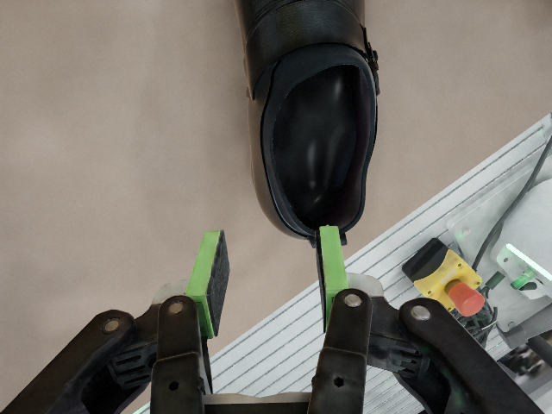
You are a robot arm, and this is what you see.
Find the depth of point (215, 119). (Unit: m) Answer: Somewhere near 0.273 m.
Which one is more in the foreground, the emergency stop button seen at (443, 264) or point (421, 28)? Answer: The nearer one is point (421, 28).
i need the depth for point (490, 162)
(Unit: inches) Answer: Its depth is about 20.9 in.
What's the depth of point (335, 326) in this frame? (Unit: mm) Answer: It's 105 mm away.
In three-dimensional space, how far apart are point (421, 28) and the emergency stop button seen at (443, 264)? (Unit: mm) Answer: Estimated: 354 mm.
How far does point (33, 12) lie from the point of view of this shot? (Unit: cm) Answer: It's 21.8 cm away.
